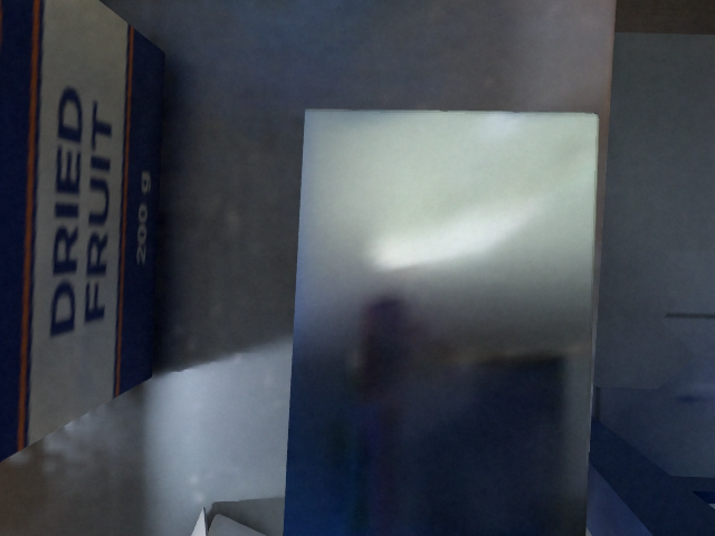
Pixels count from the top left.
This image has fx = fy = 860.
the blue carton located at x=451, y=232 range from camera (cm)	13.6
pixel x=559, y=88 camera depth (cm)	28.0
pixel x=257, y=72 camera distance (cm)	28.5
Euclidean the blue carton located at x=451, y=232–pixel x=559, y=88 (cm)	16.2
